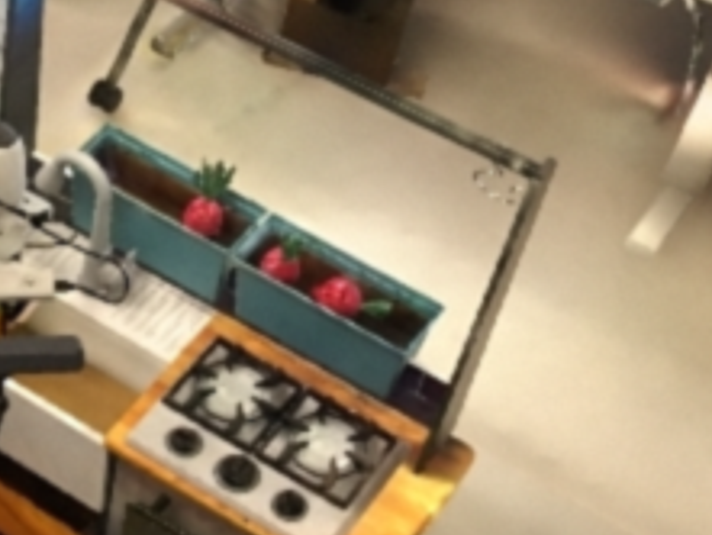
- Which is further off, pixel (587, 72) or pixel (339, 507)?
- pixel (587, 72)
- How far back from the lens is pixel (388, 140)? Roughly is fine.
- 3.6 m
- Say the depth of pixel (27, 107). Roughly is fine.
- 2.3 m
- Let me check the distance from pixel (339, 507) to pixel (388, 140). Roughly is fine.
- 1.5 m
